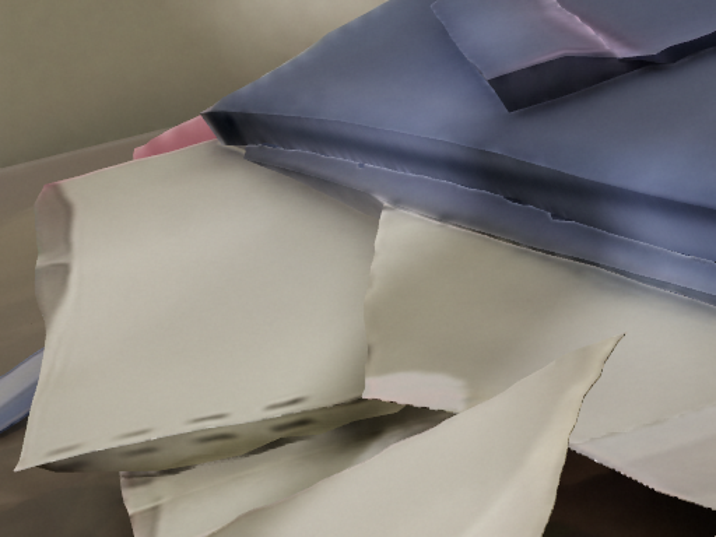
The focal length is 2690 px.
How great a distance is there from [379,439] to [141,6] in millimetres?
394

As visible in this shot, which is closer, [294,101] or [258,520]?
[258,520]

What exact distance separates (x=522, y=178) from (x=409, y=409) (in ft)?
0.18

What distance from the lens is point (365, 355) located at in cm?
56.1

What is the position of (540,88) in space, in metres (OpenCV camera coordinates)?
(0.039, -0.039, 0.578)

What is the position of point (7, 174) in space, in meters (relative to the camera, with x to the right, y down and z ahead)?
(-0.120, -0.032, 0.920)

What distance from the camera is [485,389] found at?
0.51m

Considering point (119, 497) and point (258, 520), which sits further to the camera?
point (119, 497)

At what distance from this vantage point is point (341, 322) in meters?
0.58

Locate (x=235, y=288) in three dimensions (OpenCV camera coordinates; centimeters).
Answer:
(-2.7, 0.5, 60.1)

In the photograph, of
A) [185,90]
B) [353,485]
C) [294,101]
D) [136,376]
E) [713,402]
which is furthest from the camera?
[185,90]

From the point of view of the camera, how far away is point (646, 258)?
21.09 inches

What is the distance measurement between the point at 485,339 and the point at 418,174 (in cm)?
8.1

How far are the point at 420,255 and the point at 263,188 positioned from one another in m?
0.08

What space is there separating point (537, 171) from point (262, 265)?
8.1cm

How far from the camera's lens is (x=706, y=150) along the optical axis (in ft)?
1.74

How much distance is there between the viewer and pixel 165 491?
0.56m

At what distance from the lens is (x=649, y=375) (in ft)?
1.65

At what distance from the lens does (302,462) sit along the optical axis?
550 mm

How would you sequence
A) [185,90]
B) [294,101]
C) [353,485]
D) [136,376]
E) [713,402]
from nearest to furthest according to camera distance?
1. [353,485]
2. [713,402]
3. [136,376]
4. [294,101]
5. [185,90]

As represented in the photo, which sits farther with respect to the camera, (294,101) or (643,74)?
(294,101)

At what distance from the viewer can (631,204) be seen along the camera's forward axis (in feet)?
1.74

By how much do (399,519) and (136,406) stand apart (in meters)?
0.16
